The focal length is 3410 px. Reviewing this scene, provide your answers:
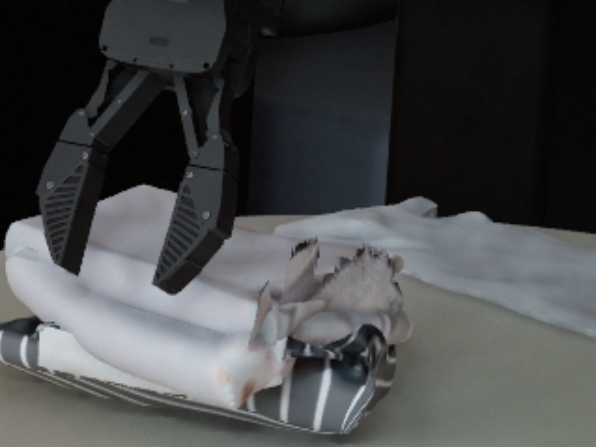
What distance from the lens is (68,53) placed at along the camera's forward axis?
11.038ft

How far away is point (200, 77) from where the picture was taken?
2026 mm

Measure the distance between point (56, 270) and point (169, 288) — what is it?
0.13 meters

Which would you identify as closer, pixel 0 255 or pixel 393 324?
pixel 393 324

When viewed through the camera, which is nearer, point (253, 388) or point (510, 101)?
point (253, 388)

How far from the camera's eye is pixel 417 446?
6.903ft

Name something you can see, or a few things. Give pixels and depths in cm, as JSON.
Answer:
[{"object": "folded white shirt", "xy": [165, 346], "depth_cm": 204.7}, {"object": "black striped shirt", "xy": [299, 403], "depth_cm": 207.6}, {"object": "white cloth", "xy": [546, 268], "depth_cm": 249.2}]

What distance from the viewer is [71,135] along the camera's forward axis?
2.05 metres

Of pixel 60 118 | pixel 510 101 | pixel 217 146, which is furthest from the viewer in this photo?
pixel 60 118

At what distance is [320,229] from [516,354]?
0.957ft

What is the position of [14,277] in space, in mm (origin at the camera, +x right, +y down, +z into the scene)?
(-177, 34, 2128)

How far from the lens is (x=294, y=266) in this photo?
81.09 inches

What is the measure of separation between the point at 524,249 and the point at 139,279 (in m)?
0.53

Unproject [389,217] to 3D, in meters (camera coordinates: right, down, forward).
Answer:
(0.070, -0.004, 2.590)

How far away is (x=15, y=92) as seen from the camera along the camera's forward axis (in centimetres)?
330.9

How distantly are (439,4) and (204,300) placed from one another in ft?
2.77

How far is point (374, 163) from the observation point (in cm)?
393.0

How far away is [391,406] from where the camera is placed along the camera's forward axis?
2.18 m
